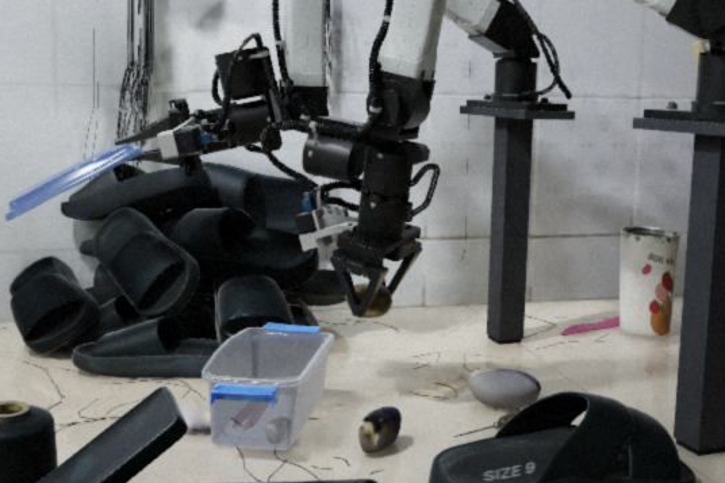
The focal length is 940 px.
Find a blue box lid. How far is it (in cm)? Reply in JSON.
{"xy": [68, 180], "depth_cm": 119.7}
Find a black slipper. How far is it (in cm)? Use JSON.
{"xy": [593, 470], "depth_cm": 87.0}
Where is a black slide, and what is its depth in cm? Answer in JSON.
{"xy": [148, 261], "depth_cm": 129.6}
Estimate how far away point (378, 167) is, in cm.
107.4
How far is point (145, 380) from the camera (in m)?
1.21
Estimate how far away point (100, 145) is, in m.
1.48
